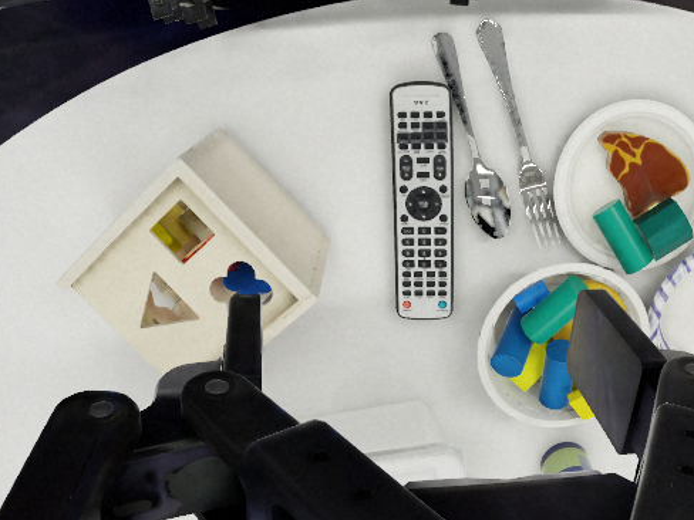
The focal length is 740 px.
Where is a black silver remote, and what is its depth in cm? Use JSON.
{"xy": [421, 147], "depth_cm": 59.0}
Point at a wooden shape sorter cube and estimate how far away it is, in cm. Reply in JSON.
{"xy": [194, 178], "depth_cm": 49.8}
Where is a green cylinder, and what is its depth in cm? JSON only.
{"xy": [632, 250], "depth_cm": 57.9}
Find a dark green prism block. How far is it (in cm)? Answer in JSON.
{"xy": [659, 229], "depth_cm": 56.8}
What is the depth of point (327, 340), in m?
0.684
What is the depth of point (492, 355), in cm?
61.0
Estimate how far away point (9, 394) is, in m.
0.752
